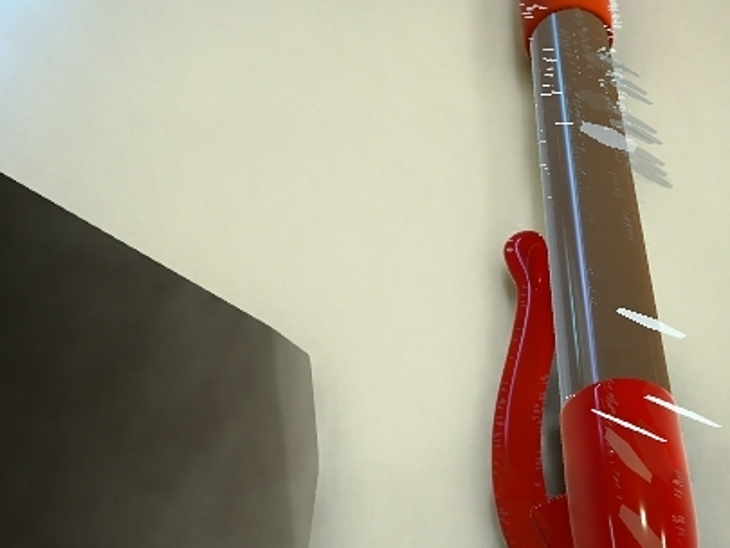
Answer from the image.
Give me the range from the camera to the pen at (x=572, y=289). Answer in millimetres. Answer in a sentence. -> The camera is separated from the pen at (x=572, y=289) by 100 mm.
Can you tell how far the spot at pixel (x=712, y=33) is from the camera, in millimetres? Answer in a sentence. -> Along the camera's viewing axis, the spot at pixel (x=712, y=33) is 147 mm out.
I want to know how far the spot at pixel (x=413, y=496) is from the camera. Answer in millimetres. Answer in a sentence. -> Seen from the camera, the spot at pixel (x=413, y=496) lies at a depth of 96 mm.
